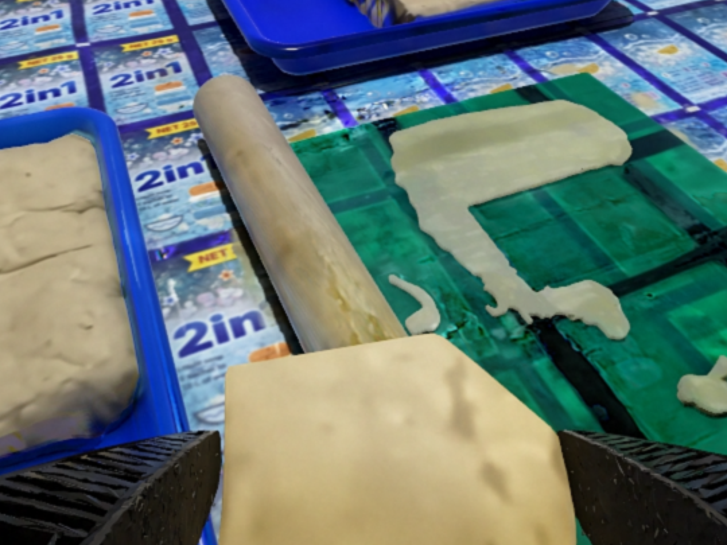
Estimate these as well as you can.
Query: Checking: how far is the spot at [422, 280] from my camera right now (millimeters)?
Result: That's 315 mm.
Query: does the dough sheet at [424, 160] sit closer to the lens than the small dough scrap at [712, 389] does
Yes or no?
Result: no
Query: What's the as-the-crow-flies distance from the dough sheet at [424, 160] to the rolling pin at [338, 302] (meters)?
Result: That's roughly 0.159 m.
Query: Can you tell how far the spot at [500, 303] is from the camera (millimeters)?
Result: Somewhere near 303 mm.
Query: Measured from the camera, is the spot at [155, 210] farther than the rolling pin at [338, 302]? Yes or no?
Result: yes
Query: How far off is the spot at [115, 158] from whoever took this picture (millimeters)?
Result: It's 322 mm away.
